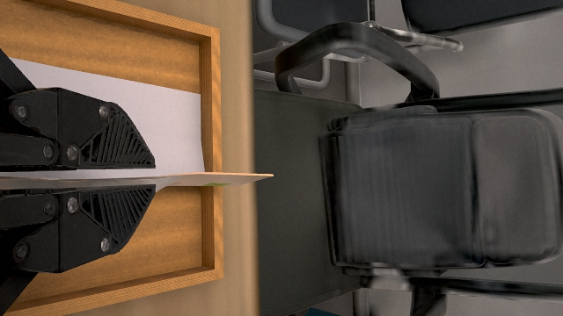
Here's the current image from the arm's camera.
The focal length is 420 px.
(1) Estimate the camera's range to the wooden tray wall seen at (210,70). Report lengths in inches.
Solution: Around 12.4 inches.
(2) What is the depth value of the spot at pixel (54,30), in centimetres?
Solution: Around 25.4 centimetres.
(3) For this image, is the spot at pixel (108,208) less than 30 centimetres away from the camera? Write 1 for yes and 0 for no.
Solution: 1
